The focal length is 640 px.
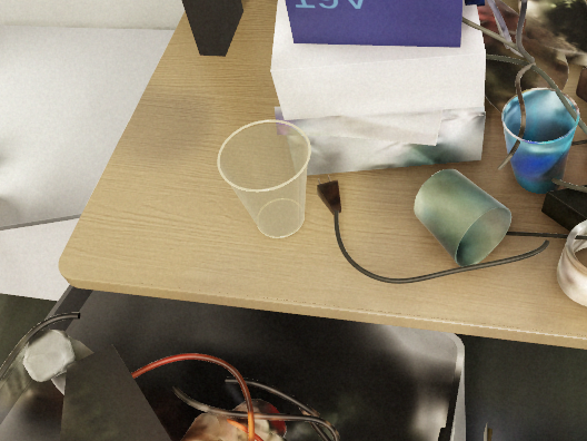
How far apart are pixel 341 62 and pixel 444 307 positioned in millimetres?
276

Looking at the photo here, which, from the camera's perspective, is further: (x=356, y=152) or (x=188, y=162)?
(x=188, y=162)

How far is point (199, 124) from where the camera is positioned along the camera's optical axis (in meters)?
0.861

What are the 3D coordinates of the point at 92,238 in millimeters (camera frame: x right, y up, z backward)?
(-240, -21, -776)

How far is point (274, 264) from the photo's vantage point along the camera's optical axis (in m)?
0.719

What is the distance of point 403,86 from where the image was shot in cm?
68.6

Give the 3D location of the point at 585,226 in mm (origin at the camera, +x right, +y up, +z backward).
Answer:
(292, -6, -632)

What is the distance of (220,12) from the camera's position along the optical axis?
898mm

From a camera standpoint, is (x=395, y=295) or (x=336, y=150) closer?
(x=395, y=295)

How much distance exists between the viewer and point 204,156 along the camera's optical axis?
0.827 meters

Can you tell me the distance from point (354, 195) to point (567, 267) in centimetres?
25.0

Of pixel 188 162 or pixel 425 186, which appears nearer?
pixel 425 186

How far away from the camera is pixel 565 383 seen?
1.190 metres

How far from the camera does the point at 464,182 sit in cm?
65.3

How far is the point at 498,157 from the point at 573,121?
0.110 meters

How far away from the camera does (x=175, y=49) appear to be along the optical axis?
3.145 feet

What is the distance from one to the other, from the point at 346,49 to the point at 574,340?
0.376m

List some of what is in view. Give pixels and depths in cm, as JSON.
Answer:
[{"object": "flat box", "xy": [345, 152], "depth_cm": 74.7}, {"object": "clear cup", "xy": [268, 149], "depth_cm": 71.1}, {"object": "white carton", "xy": [381, 71], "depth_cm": 67.2}]
